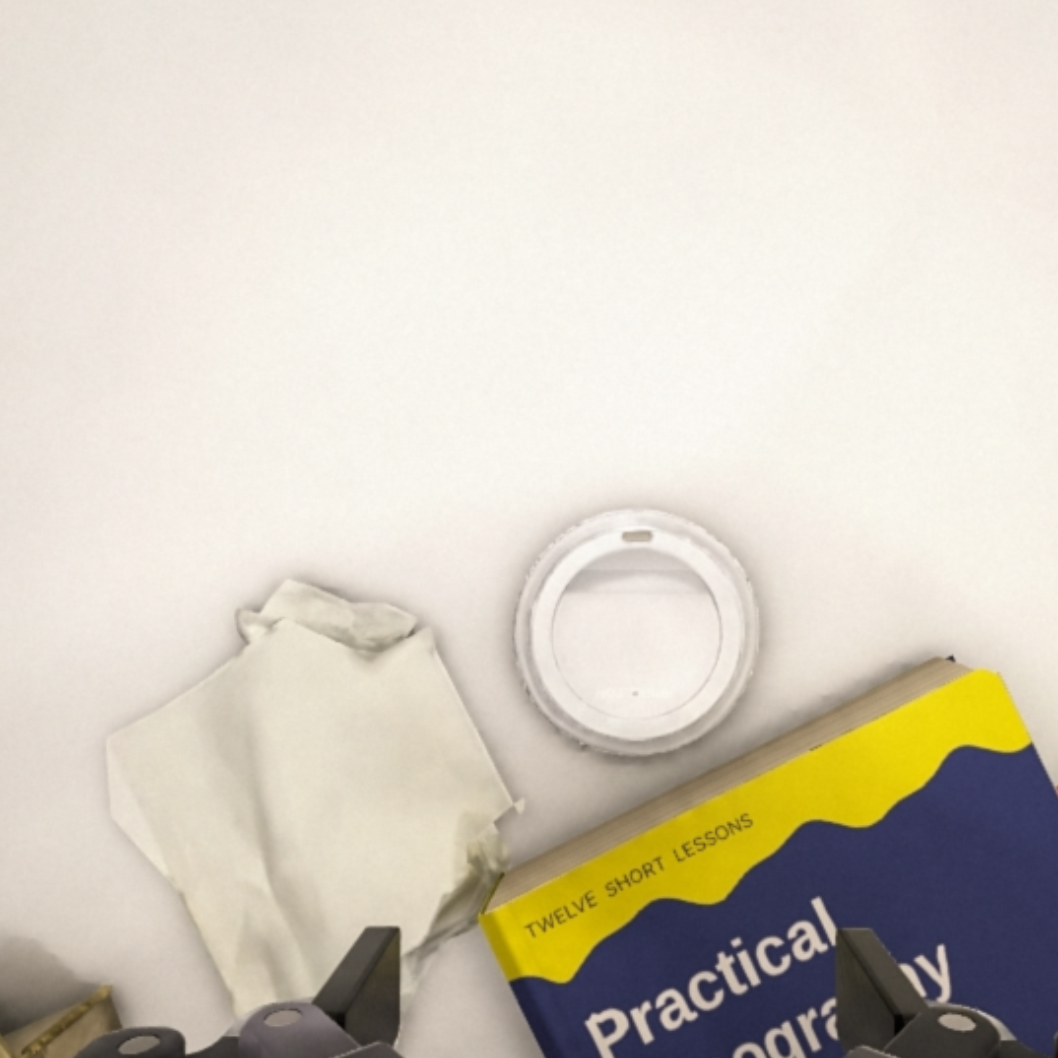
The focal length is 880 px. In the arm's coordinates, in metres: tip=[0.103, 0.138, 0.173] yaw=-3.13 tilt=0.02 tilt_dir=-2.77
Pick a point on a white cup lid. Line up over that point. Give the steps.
White cup lid: at (649, 664)
Where the gripper would land: (610, 798)
Offset right in the image: about 0.014 m
Offset up in the image: about 0.050 m
Image right, in the arm's axes = (cos(yaw), sin(yaw)) = (cos(-3.13), sin(-3.13)) = (-1.000, -0.012)
Image up, in the arm's axes = (-sin(yaw), cos(yaw)) = (0.012, -1.000)
Move = offset right * image right + offset up * image up = 0.014 * (-1.000, -0.012) + 0.050 * (0.012, -1.000) = (-0.013, -0.050) m
Target = tip + move = (0.103, 0.138) + (-0.013, -0.050) = (0.090, 0.088) m
Distance to move = sqrt((-0.013)^2 + (-0.050)^2) = 0.052 m
Lined up before the move (within 0.02 m)? 0.052 >= 0.02, so no
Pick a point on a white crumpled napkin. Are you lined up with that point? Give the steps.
White crumpled napkin: at (278, 791)
Where the gripper would land: (610, 798)
Offset right in the image: about -0.118 m
Offset up in the image: about 0.005 m
Image right, in the arm's axes = (cos(yaw), sin(yaw)) = (cos(-3.13), sin(-3.13)) = (-1.000, -0.012)
Image up, in the arm's axes = (-sin(yaw), cos(yaw)) = (0.012, -1.000)
Move = offset right * image right + offset up * image up = -0.118 * (-1.000, -0.012) + 0.005 * (0.012, -1.000) = (0.118, -0.004) m
Target = tip + move = (0.103, 0.138) + (0.118, -0.004) = (0.221, 0.134) m
Distance to move = sqrt(0.118^2 + (-0.004)^2) = 0.118 m
Lined up (within 0.02 m)? 0.118 >= 0.02, so no
